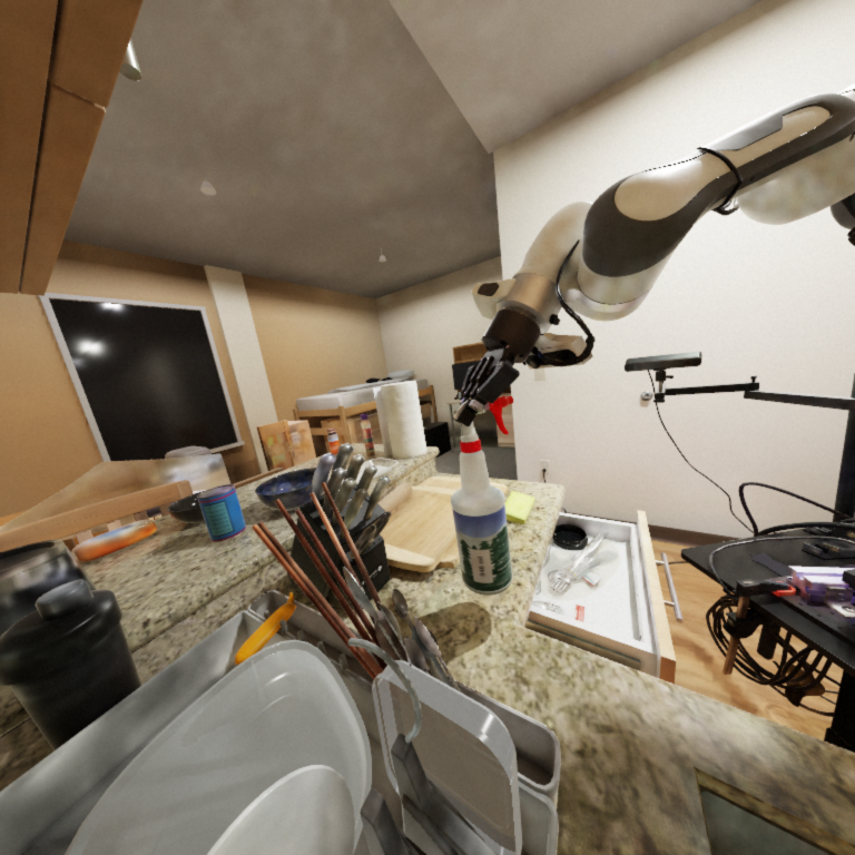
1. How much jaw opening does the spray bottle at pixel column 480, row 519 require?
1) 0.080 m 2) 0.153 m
1) 0.080 m
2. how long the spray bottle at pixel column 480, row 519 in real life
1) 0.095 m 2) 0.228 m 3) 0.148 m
2) 0.228 m
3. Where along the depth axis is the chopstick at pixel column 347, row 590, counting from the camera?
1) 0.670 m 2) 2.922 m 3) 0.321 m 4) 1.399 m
3) 0.321 m
